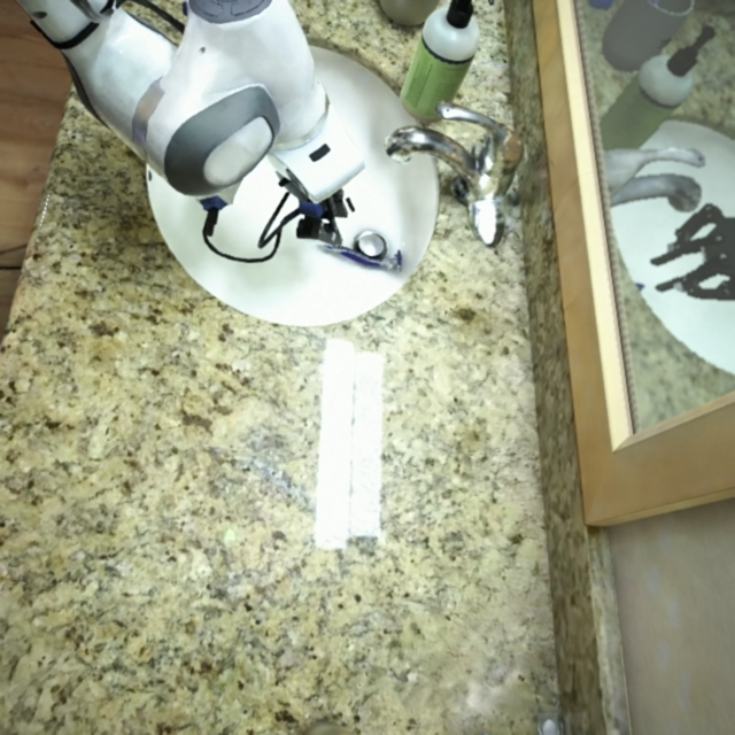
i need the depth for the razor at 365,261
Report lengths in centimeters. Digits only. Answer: 88.9
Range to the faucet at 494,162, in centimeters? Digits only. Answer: 71.2
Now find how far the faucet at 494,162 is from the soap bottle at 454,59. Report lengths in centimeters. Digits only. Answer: 12.8
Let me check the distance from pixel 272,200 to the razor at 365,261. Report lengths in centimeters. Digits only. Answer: 15.5
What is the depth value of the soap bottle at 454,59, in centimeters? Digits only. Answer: 71.8
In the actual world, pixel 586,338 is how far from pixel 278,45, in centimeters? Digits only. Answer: 37.7
